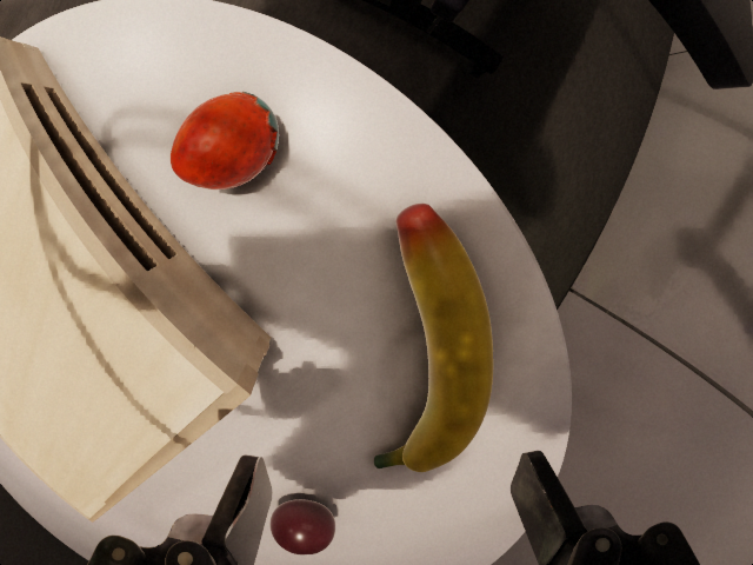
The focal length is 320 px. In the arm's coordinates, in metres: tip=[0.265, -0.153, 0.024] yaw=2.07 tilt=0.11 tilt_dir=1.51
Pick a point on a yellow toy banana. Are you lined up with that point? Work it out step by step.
Yellow toy banana: pixel (446, 301)
Going straight down, the gripper lands at: (372, 342)
Offset right in the picture: about 0.030 m
Offset up in the picture: about 0.038 m
Picture right, in the arm's axes = (cos(yaw), sin(yaw)) = (cos(2.07), sin(2.07)) = (-0.479, 0.878)
Picture up, in the arm's axes = (-sin(yaw), cos(yaw)) = (-0.878, -0.479)
Move = offset right * picture right + offset up * picture up = 0.030 * (-0.479, 0.878) + 0.038 * (-0.878, -0.479) = (-0.048, 0.008) m
Goal = tip + move = (0.265, -0.153) + (-0.048, 0.008) = (0.217, -0.145) m
Length of the move = sqrt((-0.048)^2 + 0.008^2) = 0.049 m
Lined up (within 0.02 m)? 0.049 >= 0.02, so no
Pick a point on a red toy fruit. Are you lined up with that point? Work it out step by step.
Red toy fruit: pixel (200, 151)
Going straight down, the gripper lands at: (372, 342)
Offset right in the picture: about -0.070 m
Offset up in the picture: about 0.106 m
Picture right, in the arm's axes = (cos(yaw), sin(yaw)) = (cos(2.07), sin(2.07)) = (-0.479, 0.878)
Picture up, in the arm's axes = (-sin(yaw), cos(yaw)) = (-0.878, -0.479)
Move = offset right * picture right + offset up * picture up = -0.070 * (-0.479, 0.878) + 0.106 * (-0.878, -0.479) = (-0.060, -0.112) m
Goal = tip + move = (0.265, -0.153) + (-0.060, -0.112) = (0.205, -0.265) m
Length of the move = sqrt((-0.060)^2 + (-0.112)^2) = 0.127 m
Lined up (within 0.02 m)? 0.127 >= 0.02, so no
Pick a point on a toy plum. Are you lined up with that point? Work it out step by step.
Toy plum: pixel (290, 522)
Going straight down, the gripper lands at: (372, 342)
Offset right in the picture: about -0.067 m
Offset up in the picture: about -0.141 m
Picture right, in the arm's axes = (cos(yaw), sin(yaw)) = (cos(2.07), sin(2.07)) = (-0.479, 0.878)
Picture up, in the arm's axes = (-sin(yaw), cos(yaw)) = (-0.878, -0.479)
Move = offset right * picture right + offset up * picture up = -0.067 * (-0.479, 0.878) + (-0.141) * (-0.878, -0.479) = (0.156, 0.009) m
Goal = tip + move = (0.265, -0.153) + (0.156, 0.009) = (0.421, -0.144) m
Length of the move = sqrt(0.156^2 + 0.009^2) = 0.156 m
Lined up (within 0.02 m)? 0.156 >= 0.02, so no
